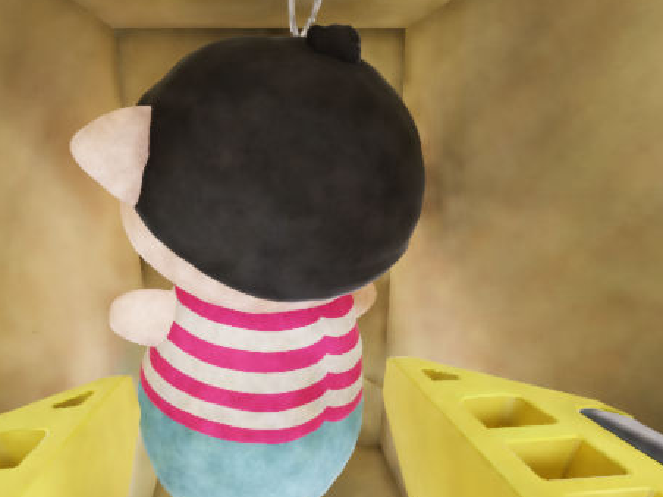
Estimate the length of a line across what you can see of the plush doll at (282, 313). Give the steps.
Physical size ~ 15.1 cm
Edges: (221, 39), (323, 493)
Size in pixels = sqrt((323 - 221)**2 + (493 - 39)**2) = 465 px
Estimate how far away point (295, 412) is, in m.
0.130
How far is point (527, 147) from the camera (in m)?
0.103
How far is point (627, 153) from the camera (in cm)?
7.5
